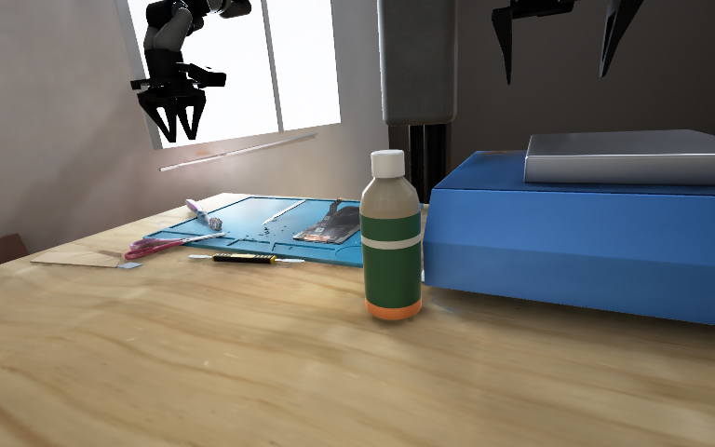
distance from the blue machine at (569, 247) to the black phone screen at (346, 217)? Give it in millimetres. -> 329 millimetres
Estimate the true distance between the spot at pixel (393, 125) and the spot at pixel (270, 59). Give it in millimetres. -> 795 millimetres
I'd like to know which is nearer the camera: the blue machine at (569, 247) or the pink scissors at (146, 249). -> the blue machine
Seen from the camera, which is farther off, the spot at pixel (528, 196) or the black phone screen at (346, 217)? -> the black phone screen at (346, 217)
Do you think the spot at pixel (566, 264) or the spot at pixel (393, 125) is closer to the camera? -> the spot at pixel (566, 264)
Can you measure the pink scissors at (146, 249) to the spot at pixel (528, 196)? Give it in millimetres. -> 452 millimetres
